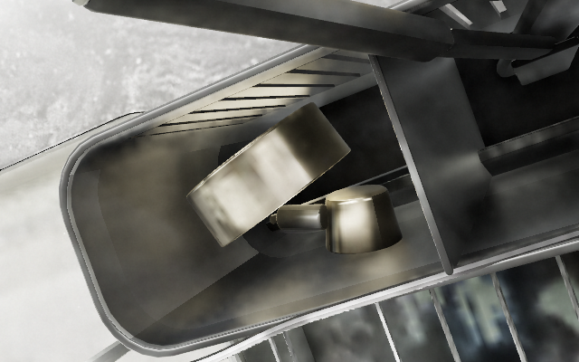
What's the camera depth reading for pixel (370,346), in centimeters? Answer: Looks like 31.5 centimetres.
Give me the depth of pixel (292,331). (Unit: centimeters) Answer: I'd say 32.1 centimetres.
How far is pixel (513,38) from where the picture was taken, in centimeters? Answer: It's about 17.1 centimetres away.
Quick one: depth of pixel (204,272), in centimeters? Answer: Roughly 22.9 centimetres.
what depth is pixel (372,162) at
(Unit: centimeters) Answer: Maybe 30.0 centimetres.
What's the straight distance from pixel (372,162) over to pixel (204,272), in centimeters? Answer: It's about 10.3 centimetres.
